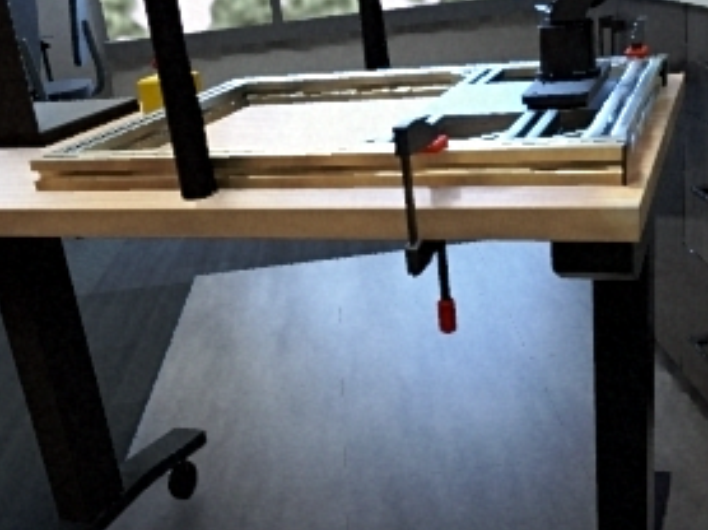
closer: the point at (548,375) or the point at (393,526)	point at (393,526)
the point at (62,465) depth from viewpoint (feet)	5
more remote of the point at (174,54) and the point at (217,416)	point at (217,416)
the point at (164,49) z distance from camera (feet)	3
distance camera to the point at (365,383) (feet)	7
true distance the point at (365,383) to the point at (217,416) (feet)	1
